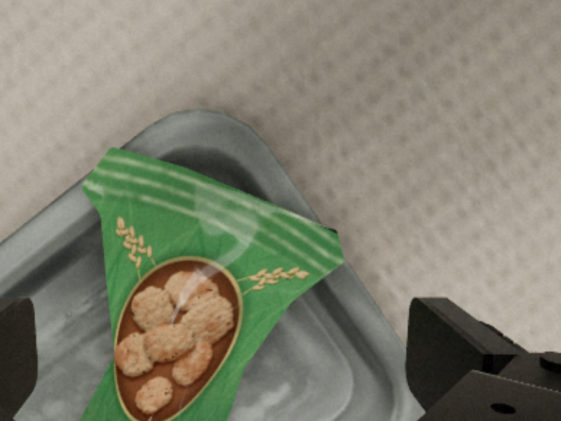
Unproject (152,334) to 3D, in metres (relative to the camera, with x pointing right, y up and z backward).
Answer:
(-0.055, -0.054, -0.238)

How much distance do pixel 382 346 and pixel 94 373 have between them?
139 millimetres

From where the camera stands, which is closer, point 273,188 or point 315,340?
point 273,188

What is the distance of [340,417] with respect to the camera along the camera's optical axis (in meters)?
0.284

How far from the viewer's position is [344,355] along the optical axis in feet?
0.918

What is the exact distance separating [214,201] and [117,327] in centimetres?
7.2

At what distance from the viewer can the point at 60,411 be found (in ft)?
0.886

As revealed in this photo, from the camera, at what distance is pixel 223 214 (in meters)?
0.242

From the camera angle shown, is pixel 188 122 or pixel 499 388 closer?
pixel 499 388

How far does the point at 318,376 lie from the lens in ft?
0.922

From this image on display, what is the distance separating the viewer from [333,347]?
0.280 meters

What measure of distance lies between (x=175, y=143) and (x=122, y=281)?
6.4 cm

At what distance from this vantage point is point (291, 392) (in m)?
0.280

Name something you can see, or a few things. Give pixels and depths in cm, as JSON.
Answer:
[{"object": "green brown snack packet", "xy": [219, 298], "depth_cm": 23.7}]

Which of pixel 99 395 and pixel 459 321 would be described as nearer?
pixel 459 321

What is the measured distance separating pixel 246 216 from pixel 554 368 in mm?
168

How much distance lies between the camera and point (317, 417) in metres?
0.284

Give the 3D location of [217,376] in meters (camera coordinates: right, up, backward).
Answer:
(-0.029, -0.075, -0.250)
